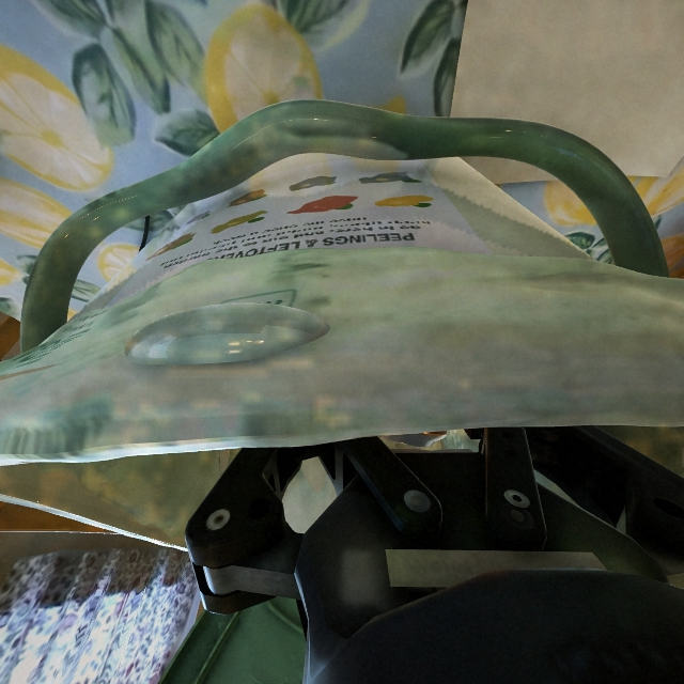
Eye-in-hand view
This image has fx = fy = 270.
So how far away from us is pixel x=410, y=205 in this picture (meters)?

0.103m.

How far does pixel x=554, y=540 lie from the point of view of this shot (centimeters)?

Close to 6.2cm.

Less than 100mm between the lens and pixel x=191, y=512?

No.

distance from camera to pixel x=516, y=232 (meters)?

The camera is 0.093m from pixel x=516, y=232.

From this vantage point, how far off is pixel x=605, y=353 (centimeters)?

It's about 4.3cm away.

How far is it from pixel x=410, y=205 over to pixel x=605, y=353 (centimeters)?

That's roughly 8.2cm.

